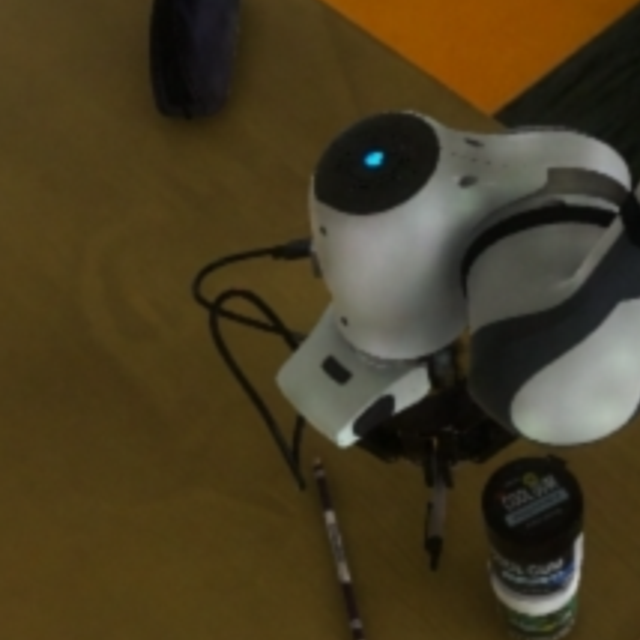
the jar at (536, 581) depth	91.8 centimeters
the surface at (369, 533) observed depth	107.6 centimeters
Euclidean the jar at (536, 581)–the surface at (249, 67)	65.9 centimeters
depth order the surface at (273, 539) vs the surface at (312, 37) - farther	the surface at (312, 37)
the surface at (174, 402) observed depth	117.4 centimeters
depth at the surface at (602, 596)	101.8 centimeters
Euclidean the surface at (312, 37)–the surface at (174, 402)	42.4 centimeters
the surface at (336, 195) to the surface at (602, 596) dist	42.6 centimeters
